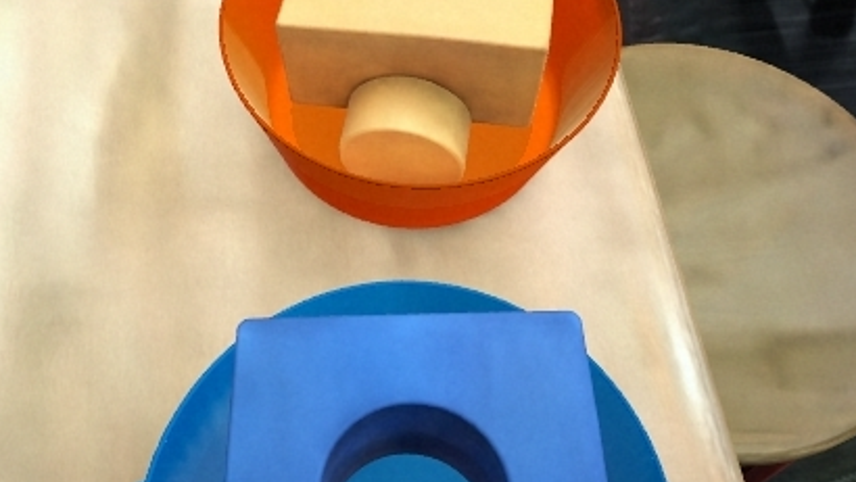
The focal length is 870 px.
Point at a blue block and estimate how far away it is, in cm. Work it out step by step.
Location: (470, 366)
Edge pixels: (226, 451), (602, 451)
Size in the image = 602 − 226 = 376 px
Physical size ≈ 7.5 cm
Distance from the camera = focal length × physical size / size in the image = 870 × 7.5 / 376 = 17.4 cm
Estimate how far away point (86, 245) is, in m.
0.277
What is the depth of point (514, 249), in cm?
27.9
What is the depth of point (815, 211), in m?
0.642
